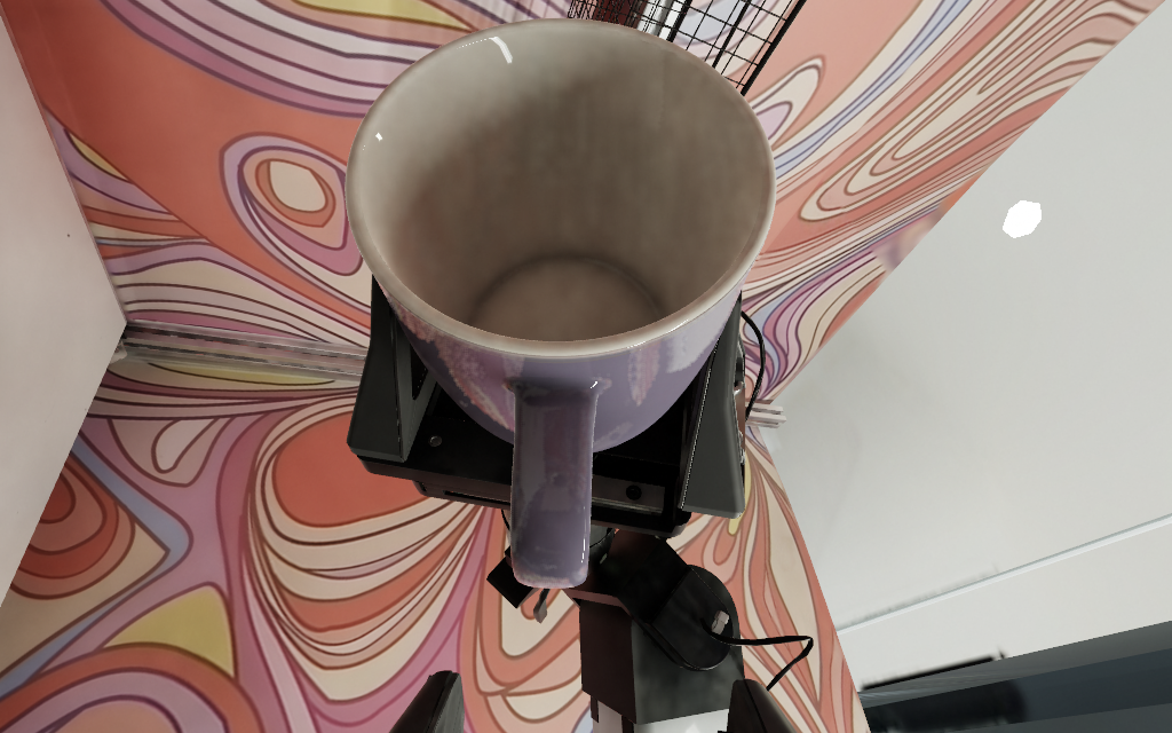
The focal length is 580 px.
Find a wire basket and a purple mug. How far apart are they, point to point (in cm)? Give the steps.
Wire basket: pixel (784, 26), depth ~ 30.9 cm
Purple mug: pixel (498, 174), depth ~ 16.7 cm
Difference across the image ~ 18.2 cm
Depth difference = 30.9 - 16.7 = 14.2 cm
Straight-line distance = sqrt(difference across the image**2 + depth difference**2) = sqrt(18.2**2 + 14.2**2) = 23.1 cm
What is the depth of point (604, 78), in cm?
14.3
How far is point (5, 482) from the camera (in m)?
0.465
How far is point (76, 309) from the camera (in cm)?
53.8
